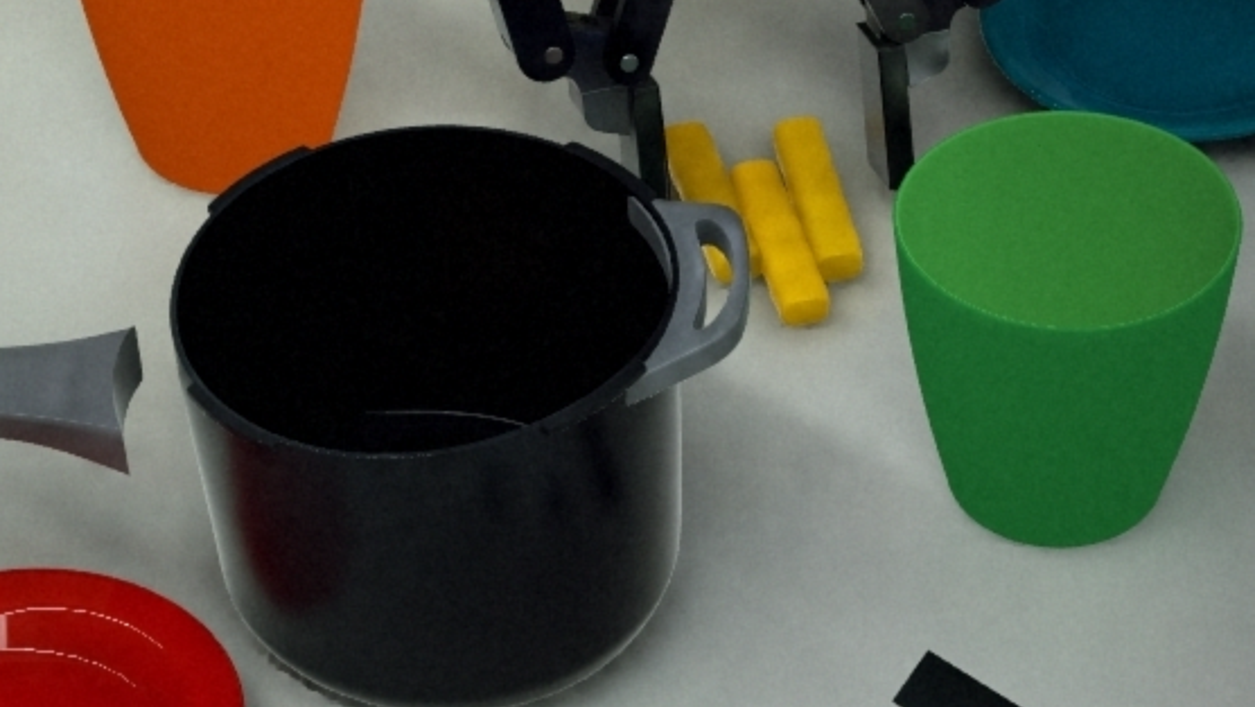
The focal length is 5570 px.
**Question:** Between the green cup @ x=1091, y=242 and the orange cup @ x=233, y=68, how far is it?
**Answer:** ~0.7 feet

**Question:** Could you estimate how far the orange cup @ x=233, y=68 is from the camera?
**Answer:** ~4.4 feet

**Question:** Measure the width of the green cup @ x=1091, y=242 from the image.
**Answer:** ~0.2 feet

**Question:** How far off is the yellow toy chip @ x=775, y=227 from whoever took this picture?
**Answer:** ~4.4 feet

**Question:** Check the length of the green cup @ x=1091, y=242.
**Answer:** ~0.3 feet

